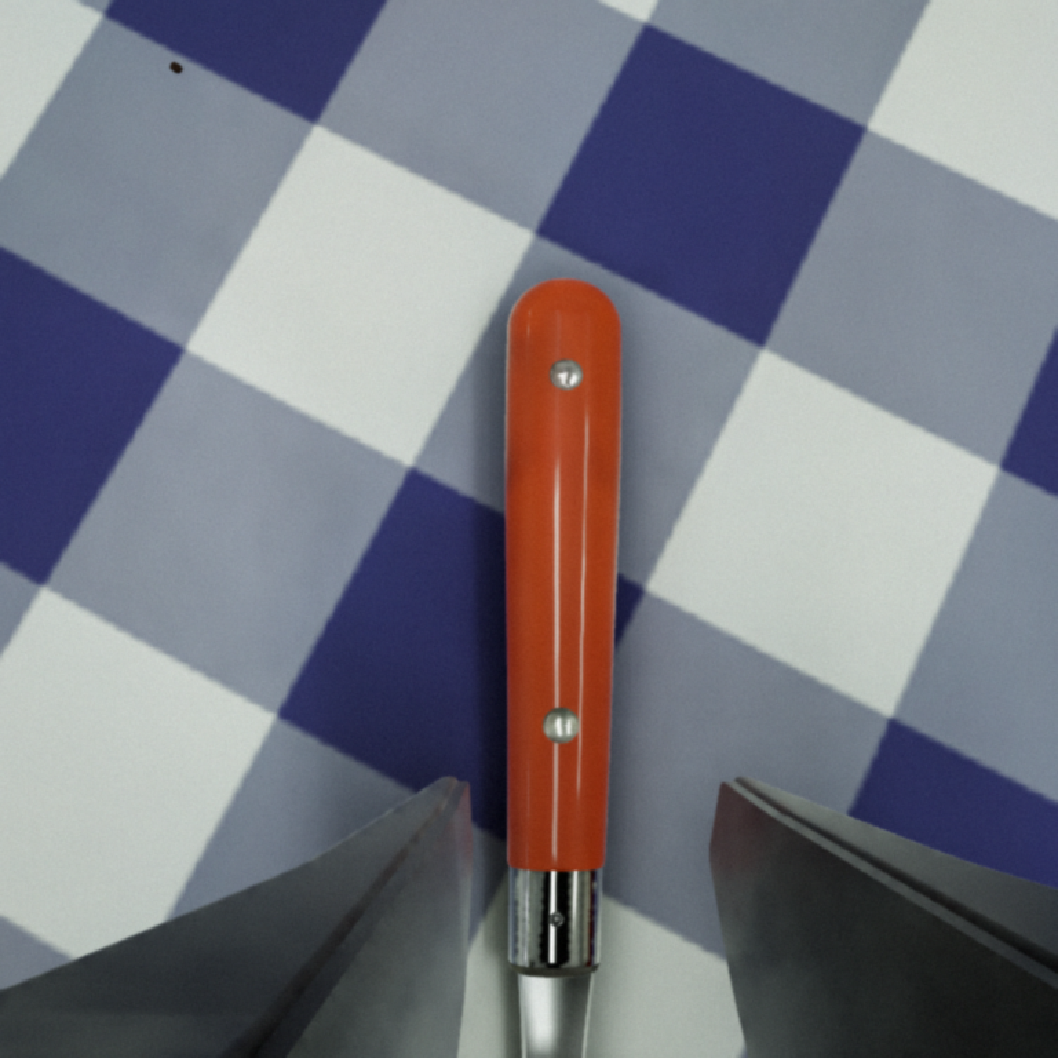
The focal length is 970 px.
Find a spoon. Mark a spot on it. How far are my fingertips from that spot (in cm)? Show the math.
Where the fingertips would meet: pixel (593, 812), depth ≈ 9.5 cm
Spoon: pixel (580, 382), depth ≈ 14.1 cm
Forward = object depth − fingertip depth = 14.1 − 9.5 = 4.6 cm
Right of the fingertips ≈ 0.1 cm
Down from the fingertips ≈ -4.9 cm
Distance = √(forward² + right² + down²) = √(4.6² + 0.1² + (-4.9)²) = 6.7 cm
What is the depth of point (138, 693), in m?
0.15
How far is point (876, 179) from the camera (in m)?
0.16
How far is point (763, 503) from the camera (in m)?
0.15
